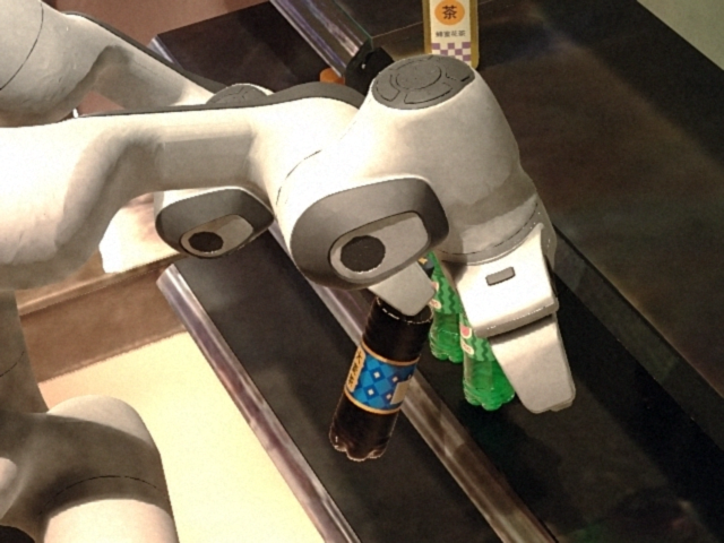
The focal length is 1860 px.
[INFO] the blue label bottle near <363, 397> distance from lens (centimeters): 189
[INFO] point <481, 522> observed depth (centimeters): 264
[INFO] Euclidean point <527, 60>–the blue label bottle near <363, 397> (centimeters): 40
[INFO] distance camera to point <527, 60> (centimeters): 196
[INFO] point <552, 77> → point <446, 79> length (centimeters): 68
